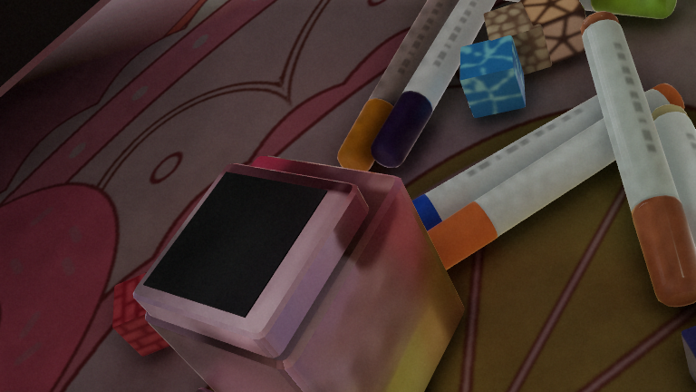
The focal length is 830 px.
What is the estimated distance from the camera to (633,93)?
258mm

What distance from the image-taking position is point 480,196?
0.276m

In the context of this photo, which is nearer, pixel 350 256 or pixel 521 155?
pixel 350 256

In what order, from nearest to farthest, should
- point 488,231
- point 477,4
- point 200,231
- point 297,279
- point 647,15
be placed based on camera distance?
point 297,279 → point 200,231 → point 488,231 → point 647,15 → point 477,4

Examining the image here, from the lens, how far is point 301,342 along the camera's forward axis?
0.196 meters

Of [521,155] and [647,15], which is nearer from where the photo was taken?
[521,155]

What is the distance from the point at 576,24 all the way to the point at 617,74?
0.172 feet

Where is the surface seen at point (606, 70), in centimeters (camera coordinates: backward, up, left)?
(-26.5, 4.0, -8.2)

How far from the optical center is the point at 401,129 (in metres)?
0.309

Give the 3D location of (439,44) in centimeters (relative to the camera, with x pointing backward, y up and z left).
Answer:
(-33.2, 6.0, -3.6)

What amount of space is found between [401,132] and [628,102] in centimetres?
8.5

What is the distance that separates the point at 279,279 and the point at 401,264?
42 millimetres

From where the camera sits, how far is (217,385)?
238 millimetres

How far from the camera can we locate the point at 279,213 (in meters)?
0.210

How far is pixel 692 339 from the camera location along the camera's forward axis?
0.204m

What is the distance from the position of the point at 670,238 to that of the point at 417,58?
0.460 ft

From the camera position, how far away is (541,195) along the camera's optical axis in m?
0.266
